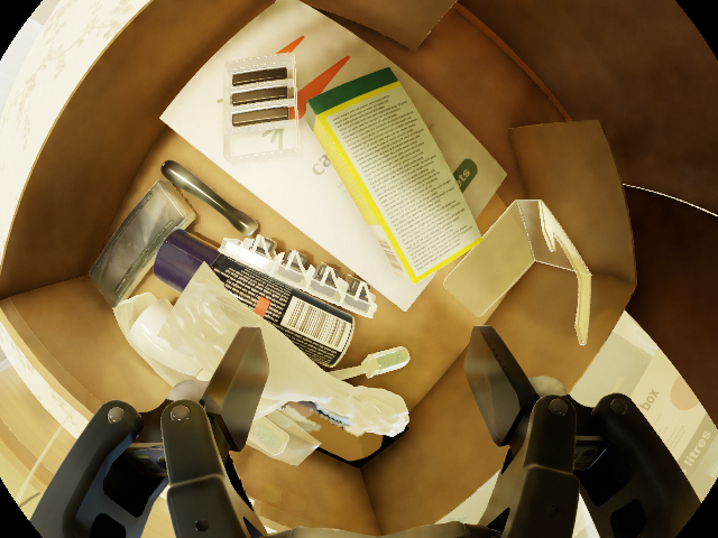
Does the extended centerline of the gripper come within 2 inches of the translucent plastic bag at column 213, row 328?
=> No.
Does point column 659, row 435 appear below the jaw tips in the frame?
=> Yes.
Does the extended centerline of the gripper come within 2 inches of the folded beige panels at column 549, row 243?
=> No.
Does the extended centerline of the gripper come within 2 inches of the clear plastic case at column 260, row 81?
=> No.
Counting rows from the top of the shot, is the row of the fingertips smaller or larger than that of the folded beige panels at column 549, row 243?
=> Larger.
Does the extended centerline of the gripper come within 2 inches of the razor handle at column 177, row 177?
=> No.
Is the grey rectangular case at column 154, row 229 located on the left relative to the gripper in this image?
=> Yes.
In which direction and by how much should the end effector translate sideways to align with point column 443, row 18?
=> Right: 2.2 inches.
